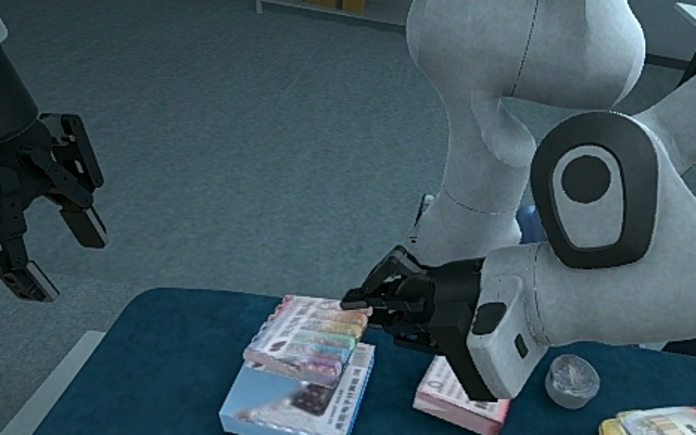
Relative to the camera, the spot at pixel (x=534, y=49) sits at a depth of 0.443 m.
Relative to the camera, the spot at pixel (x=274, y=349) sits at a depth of 0.474 m.
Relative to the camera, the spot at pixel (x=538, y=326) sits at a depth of 0.332 m.
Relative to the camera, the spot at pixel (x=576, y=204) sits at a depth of 0.294 m.
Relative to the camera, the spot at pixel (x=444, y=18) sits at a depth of 0.462 m.
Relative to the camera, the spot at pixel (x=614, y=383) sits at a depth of 0.556 m.
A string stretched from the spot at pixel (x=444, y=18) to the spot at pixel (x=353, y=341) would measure 0.333 m.
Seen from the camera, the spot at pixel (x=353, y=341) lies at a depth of 0.456 m.
